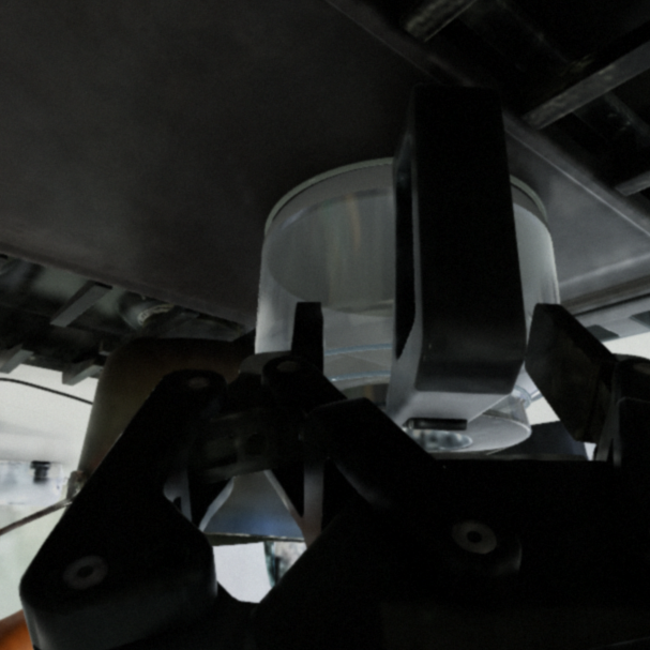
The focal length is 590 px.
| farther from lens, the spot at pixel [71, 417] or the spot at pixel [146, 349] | the spot at pixel [71, 417] |
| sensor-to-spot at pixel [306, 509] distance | 112 millimetres |
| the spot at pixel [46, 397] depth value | 736 millimetres |
